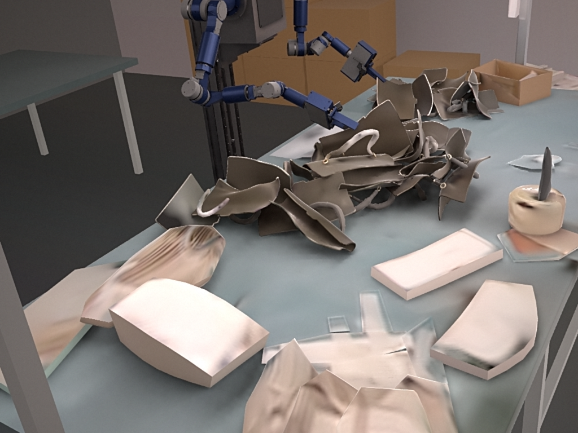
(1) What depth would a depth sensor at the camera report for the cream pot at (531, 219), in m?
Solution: 1.73
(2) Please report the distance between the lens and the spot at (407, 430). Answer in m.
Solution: 1.12
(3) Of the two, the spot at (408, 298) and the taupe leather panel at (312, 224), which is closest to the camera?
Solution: spot at (408, 298)
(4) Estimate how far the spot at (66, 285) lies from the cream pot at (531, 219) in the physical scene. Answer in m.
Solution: 1.24
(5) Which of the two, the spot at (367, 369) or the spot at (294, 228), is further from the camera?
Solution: spot at (294, 228)
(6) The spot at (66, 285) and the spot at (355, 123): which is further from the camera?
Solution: spot at (355, 123)
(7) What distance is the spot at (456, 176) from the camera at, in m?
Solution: 1.92
